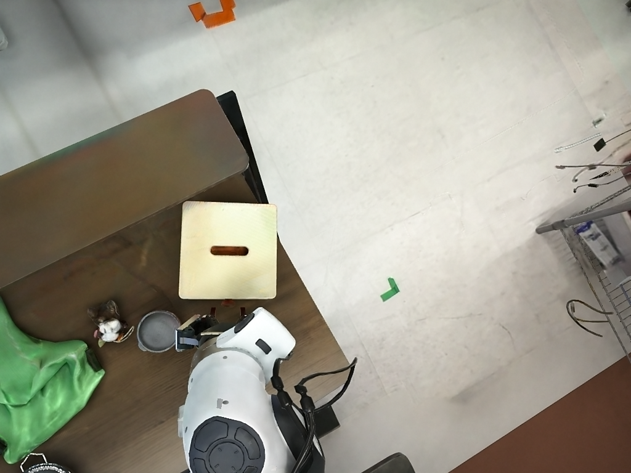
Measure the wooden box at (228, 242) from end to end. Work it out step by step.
Actual span ≈ 16.9 cm
Edges: (226, 307), (230, 202)
Span in the image = √((230 − 226)² + (307 − 202)²) = 105 px
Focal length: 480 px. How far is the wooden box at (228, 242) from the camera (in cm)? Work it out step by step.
Depth = focal length × actual span ÷ span in the image = 480 × 16.9 ÷ 105 = 77.3 cm
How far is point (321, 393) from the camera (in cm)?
85.2
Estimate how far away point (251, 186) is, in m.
0.921
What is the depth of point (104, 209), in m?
0.710
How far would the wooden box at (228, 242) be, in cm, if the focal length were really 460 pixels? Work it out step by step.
Depth = focal length × actual span ÷ span in the image = 460 × 16.9 ÷ 105 = 74.0 cm
